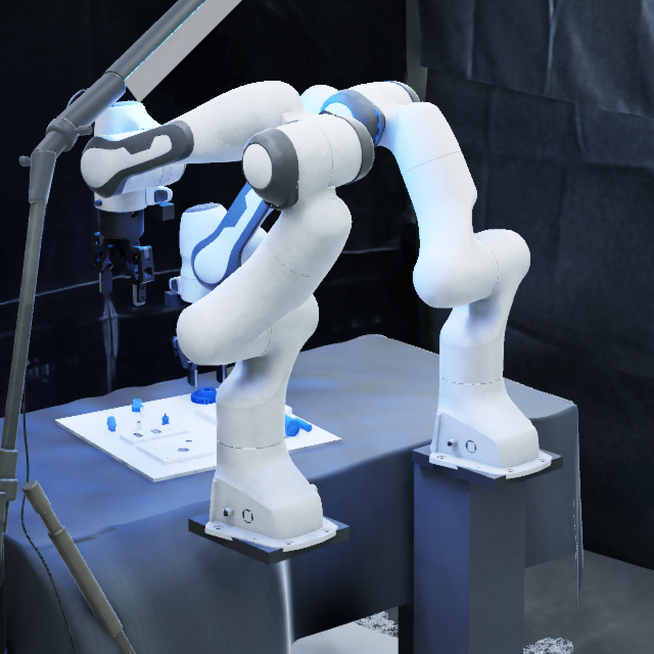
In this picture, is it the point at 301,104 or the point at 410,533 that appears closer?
the point at 301,104

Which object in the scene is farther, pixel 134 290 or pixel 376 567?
pixel 376 567

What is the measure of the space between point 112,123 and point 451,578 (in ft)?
3.30

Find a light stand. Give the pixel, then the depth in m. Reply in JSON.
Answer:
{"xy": [160, 47], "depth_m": 3.870}

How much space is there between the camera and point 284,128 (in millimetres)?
3545

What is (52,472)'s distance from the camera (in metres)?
4.14

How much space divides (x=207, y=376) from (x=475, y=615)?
2.639ft

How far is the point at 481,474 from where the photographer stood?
4053 millimetres

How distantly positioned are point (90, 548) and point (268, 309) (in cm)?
50.2

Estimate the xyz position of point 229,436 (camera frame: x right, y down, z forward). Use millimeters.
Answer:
(-155, 175, 3786)

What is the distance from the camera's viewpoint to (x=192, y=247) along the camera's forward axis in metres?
4.38

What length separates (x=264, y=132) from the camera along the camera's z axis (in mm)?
3529

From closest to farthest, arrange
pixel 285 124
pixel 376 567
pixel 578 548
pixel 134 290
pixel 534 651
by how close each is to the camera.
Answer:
pixel 285 124
pixel 134 290
pixel 376 567
pixel 578 548
pixel 534 651

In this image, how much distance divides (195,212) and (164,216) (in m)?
0.38

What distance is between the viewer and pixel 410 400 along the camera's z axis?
14.812 feet

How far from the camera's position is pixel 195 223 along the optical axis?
4.36 metres

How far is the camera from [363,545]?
13.852ft

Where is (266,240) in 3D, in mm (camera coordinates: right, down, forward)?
(-93, -132, 3636)
